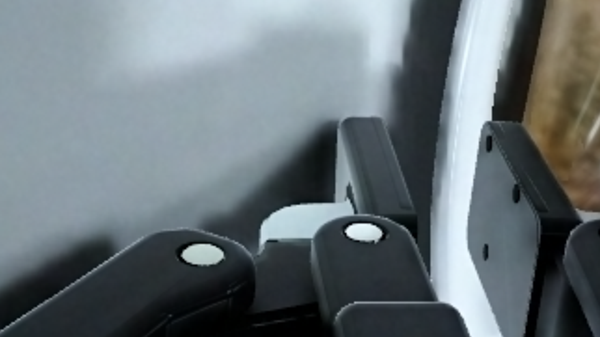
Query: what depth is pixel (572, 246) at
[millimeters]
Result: The depth is 126 millimeters.
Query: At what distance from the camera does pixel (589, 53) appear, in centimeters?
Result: Estimated at 20.3 centimeters.
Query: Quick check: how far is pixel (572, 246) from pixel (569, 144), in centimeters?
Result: roughly 8.3 centimeters
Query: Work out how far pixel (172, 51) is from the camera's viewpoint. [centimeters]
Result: It's 13.1 centimeters away.
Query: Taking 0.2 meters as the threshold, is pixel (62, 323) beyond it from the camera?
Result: no
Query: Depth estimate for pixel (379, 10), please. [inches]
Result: Somewhere near 6.7 inches.
